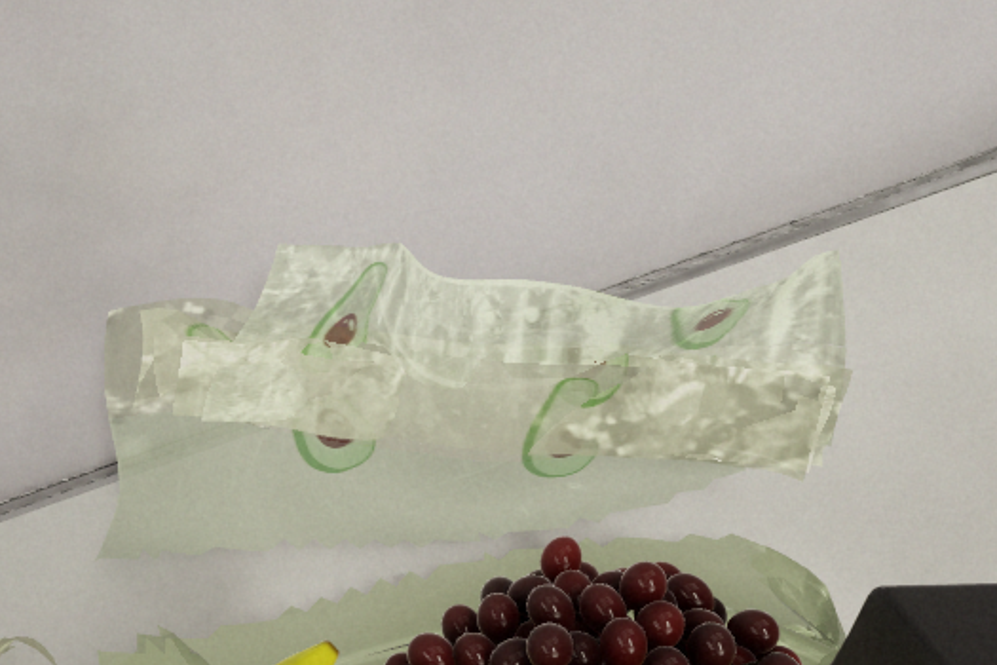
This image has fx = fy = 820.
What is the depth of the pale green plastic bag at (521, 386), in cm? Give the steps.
Real size ≈ 34.2 cm
Opposite edges: (106, 407), (852, 371)
Apparent size = √((852 - 106)² + (407 - 371)²) = 747 px
Depth = focal length · real size / apparent size = 820 · 34.2 / 747 = 37.5 cm
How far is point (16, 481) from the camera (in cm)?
45.4
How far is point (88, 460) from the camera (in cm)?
46.6
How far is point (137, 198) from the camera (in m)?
0.363
